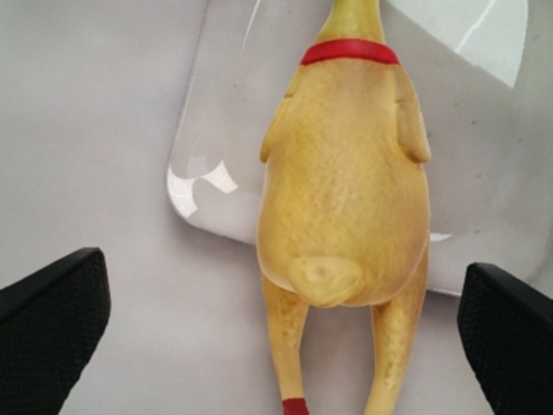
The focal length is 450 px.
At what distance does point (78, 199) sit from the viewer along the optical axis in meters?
0.337

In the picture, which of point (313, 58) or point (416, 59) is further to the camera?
point (416, 59)

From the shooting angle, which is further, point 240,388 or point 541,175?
point 240,388

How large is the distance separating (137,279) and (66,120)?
137 mm

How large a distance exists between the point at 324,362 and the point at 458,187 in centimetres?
13.4

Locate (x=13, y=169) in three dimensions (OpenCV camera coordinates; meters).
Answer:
(-0.209, -0.030, 0.356)

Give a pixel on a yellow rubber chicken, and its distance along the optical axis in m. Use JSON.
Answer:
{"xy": [365, 196], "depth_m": 0.189}

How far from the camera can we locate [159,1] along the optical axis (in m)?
0.334

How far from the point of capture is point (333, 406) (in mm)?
276

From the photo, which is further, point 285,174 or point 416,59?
point 416,59

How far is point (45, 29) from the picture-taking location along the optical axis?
359 millimetres

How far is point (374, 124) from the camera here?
8.03 inches

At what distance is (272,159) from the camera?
0.695 ft

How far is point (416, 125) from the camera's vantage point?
211mm

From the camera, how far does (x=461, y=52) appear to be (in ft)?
0.880

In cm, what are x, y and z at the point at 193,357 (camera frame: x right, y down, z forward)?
(-5.6, 10.1, 30.3)

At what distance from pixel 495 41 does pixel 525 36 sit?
0.016m

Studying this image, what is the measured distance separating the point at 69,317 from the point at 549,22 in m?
0.283
